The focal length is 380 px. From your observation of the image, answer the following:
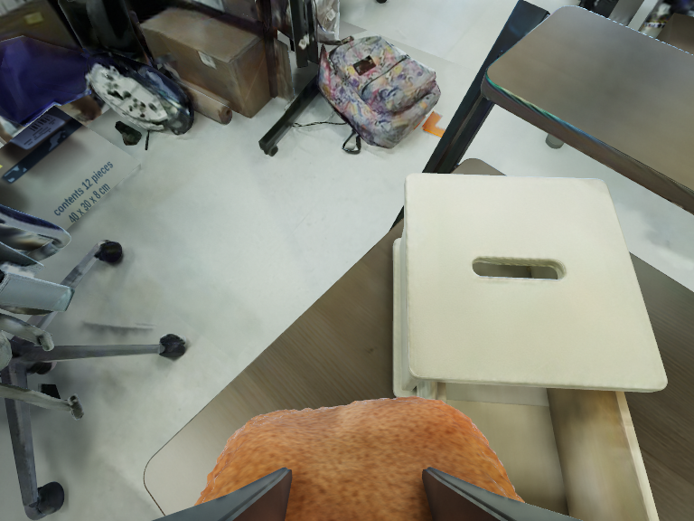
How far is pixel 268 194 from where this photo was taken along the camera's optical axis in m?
1.314

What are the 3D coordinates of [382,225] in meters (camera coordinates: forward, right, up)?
(1.244, 0.117, 0.114)

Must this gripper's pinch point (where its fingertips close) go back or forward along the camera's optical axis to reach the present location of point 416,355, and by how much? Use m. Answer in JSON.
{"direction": "forward", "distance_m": 0.121}

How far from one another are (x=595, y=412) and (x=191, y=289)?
110.4cm

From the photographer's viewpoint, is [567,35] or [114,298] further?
[114,298]

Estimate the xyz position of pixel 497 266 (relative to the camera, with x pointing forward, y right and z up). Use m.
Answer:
(0.363, 0.144, -0.006)

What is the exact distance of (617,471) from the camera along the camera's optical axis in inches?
8.82

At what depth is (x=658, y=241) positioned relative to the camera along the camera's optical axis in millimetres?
1196

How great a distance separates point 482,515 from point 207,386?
1.076 metres

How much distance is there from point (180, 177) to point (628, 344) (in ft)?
4.610

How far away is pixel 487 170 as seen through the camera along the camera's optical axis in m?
0.429

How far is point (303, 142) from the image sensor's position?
4.671 feet

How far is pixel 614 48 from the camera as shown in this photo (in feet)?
1.072

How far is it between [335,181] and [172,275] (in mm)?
617

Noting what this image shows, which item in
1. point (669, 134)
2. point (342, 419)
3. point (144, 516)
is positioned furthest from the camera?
point (144, 516)

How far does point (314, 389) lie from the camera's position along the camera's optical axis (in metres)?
0.323

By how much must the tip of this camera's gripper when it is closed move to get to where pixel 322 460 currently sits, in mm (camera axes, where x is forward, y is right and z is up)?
(6, -10, 3)

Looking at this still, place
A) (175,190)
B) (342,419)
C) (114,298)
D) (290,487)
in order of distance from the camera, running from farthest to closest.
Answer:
(175,190) → (114,298) → (342,419) → (290,487)

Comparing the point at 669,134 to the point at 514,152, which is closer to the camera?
the point at 669,134

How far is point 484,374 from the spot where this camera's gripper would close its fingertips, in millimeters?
139

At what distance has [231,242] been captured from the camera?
1225 millimetres

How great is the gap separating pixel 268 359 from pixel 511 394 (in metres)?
0.205

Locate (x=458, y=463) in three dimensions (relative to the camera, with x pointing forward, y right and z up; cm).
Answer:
(11.1, 3.3, -5.9)

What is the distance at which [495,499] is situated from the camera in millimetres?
65

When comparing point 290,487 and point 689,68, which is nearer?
point 290,487

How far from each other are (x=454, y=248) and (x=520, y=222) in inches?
2.08

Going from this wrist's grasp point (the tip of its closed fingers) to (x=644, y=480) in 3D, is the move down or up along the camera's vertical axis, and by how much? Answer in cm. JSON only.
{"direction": "down", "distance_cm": 5.9}
